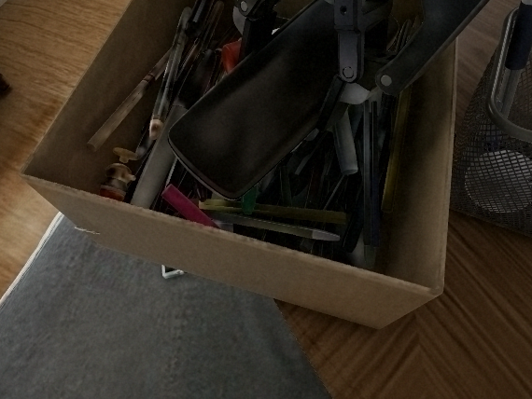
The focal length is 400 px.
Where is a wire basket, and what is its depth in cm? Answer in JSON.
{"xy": [463, 146], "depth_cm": 24.2}
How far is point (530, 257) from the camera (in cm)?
26.6
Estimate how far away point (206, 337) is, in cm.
70.0
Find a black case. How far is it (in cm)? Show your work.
Pixel: (217, 139)
Edge pixels: (238, 64), (306, 137)
Size in pixels = sqrt((306 - 238)**2 + (137 - 64)**2) = 100 px
Actual size ~ 5.7 cm
Distance = focal length * actual size / size in pixels = 400 * 5.7 / 100 = 22.8 cm
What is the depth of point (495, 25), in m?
0.373
